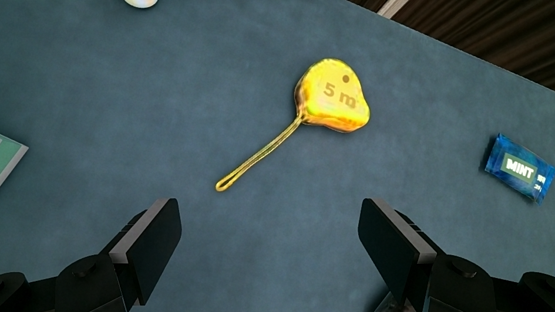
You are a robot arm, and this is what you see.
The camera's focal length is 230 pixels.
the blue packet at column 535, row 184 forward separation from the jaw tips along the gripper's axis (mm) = 183
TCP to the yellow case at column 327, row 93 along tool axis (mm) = 152
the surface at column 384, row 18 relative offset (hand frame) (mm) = right 160, up 138, forward 264
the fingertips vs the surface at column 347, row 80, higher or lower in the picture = lower
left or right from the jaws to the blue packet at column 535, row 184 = right
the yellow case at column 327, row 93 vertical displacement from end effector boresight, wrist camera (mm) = up 46
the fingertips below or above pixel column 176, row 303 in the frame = above
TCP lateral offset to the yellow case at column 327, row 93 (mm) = right 63
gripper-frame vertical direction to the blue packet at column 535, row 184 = down
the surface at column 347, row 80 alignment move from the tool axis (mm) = right 87, up 60
